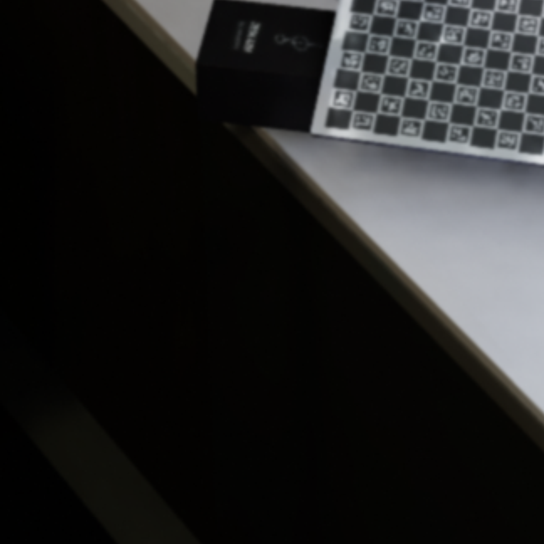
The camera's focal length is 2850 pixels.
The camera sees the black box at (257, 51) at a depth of 2.39m.
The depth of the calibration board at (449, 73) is 2.36m.
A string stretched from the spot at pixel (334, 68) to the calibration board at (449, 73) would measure 0.09m.
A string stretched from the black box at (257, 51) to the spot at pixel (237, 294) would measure 0.33m.
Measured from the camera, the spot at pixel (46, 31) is 2.81m away.
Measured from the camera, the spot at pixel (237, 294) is 2.64m away.
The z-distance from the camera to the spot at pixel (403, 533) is 2.55m.
